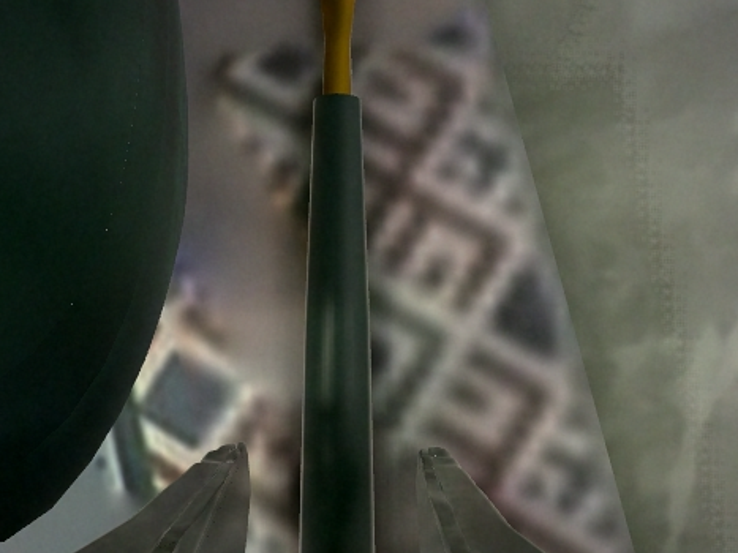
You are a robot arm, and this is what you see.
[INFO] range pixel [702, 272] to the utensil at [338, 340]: 7.3 cm
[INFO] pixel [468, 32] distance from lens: 17.0 cm
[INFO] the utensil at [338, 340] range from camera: 15.3 cm
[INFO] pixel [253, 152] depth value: 16.8 cm
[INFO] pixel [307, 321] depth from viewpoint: 15.6 cm
